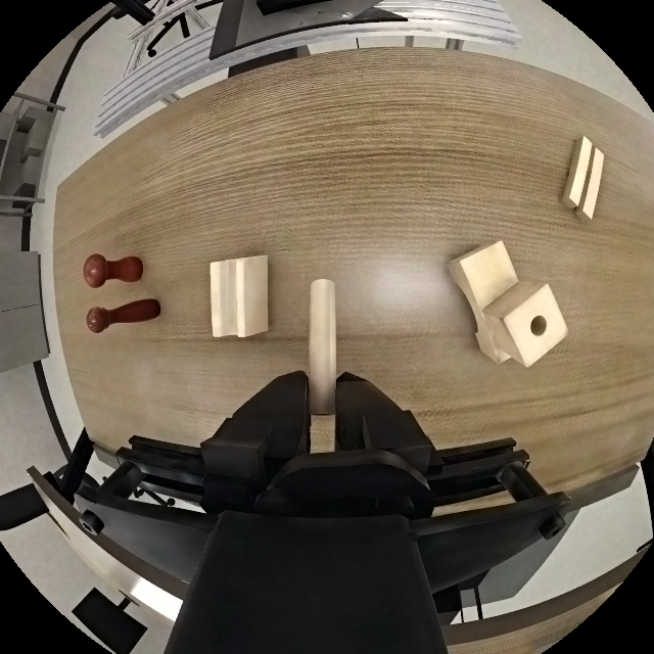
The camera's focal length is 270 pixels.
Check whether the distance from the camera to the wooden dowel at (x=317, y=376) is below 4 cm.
No.
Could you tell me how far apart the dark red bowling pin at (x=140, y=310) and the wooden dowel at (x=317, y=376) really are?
Straight line: 17.6 cm.
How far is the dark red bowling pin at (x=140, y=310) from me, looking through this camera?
17.9 cm or so.
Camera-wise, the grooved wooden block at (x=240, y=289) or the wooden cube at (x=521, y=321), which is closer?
It's the wooden cube.
